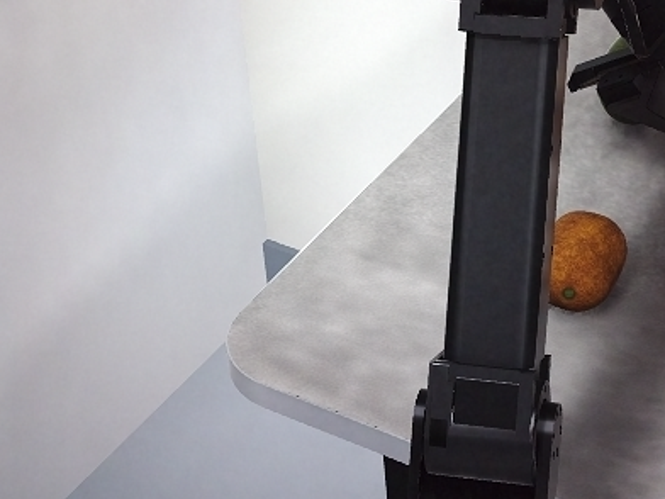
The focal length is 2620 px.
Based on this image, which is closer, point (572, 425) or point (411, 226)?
point (572, 425)

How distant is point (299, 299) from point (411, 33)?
0.86 m

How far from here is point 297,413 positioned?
1.72m

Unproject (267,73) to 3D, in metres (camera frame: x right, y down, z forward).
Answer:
(-0.069, -0.185, 2.762)

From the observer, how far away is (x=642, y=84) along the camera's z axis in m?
1.77

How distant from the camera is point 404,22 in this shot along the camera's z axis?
2601 millimetres

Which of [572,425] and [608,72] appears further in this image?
[608,72]

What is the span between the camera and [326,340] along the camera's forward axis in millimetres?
1752

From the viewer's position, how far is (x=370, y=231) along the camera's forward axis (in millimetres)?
1839

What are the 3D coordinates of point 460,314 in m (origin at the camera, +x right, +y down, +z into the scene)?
(0.071, 0.036, 1.453)

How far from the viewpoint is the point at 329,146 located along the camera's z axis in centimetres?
277.2

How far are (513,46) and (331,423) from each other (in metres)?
0.37

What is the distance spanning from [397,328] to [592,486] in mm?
200

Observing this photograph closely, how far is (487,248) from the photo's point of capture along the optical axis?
1444 mm

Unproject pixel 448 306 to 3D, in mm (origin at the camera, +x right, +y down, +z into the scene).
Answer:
(65, 32, 1457)

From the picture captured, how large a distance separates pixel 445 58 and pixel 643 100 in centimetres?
84.3

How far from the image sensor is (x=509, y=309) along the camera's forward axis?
1.45m

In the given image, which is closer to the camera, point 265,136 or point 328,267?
point 328,267

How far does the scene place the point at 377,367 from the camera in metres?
1.73

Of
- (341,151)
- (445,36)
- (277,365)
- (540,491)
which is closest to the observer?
(540,491)

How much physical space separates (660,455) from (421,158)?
0.35 meters

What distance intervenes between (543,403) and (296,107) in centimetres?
132.5

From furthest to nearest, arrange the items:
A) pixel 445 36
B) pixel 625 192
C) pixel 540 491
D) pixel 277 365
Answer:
pixel 445 36 > pixel 625 192 > pixel 277 365 > pixel 540 491
